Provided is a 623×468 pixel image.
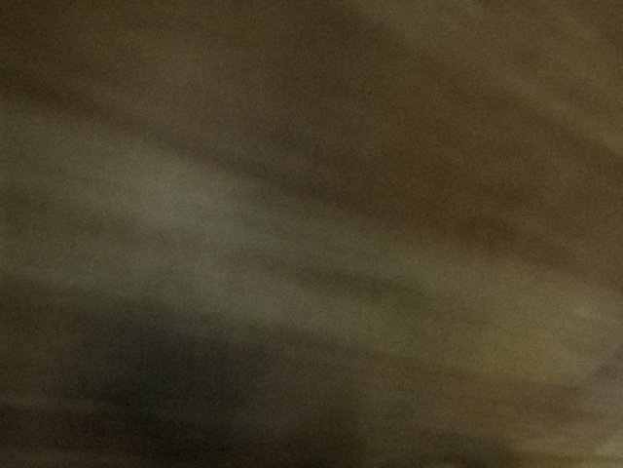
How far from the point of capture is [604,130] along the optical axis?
11.0 cm

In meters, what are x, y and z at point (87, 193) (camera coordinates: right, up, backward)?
(-0.030, 0.005, -0.090)

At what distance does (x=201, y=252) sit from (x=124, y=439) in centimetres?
4.7

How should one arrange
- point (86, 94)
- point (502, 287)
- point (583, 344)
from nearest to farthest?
point (86, 94) → point (502, 287) → point (583, 344)

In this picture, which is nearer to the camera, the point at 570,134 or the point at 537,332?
the point at 570,134

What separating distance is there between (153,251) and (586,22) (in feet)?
0.23

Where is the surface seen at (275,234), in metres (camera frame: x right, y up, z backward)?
(-0.005, 0.000, -0.104)

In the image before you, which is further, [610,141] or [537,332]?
[537,332]

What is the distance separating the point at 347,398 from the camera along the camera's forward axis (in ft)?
0.46

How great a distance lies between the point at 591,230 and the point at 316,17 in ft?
0.24

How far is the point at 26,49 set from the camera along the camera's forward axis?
0.248ft

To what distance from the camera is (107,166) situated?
0.289 ft

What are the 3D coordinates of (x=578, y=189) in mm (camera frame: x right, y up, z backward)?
(47, 8, -117)

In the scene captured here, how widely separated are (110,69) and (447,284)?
0.07 m

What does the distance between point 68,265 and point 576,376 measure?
12.1 centimetres

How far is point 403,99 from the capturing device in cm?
9.5

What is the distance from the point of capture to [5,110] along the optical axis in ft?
0.26

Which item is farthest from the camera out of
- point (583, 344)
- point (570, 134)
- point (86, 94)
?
point (583, 344)

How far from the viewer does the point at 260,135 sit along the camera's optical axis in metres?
0.09

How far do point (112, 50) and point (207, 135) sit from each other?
0.055ft

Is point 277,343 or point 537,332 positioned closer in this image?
point 277,343

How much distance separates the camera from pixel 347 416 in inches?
5.67

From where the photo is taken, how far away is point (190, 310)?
0.360ft
